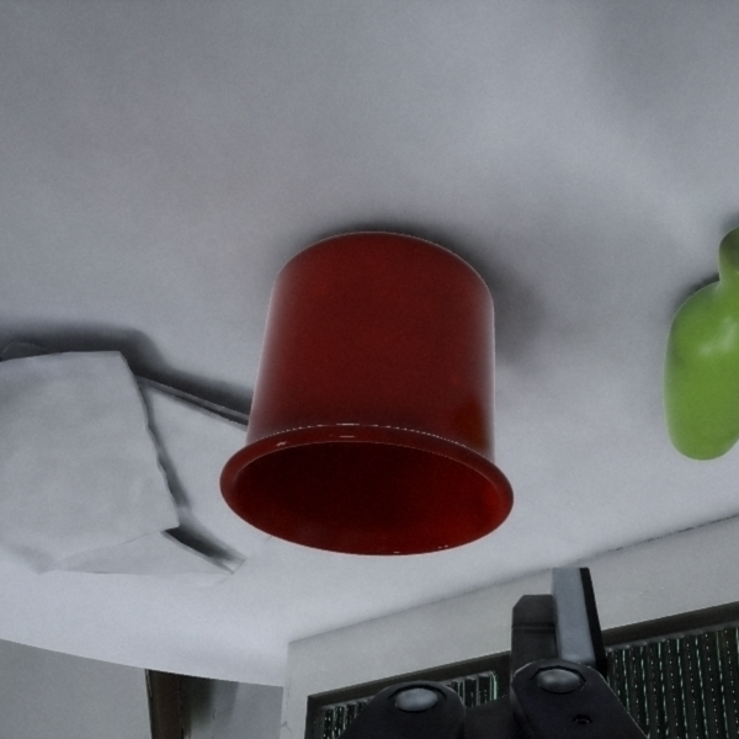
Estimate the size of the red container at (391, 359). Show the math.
Real size ~ 11.3 cm
Opposite edges: (366, 231), (366, 555)
Apparent size = 555 - 231 = 324 px
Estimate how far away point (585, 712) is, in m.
0.110
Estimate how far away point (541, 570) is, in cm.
57.8
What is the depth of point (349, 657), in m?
0.670
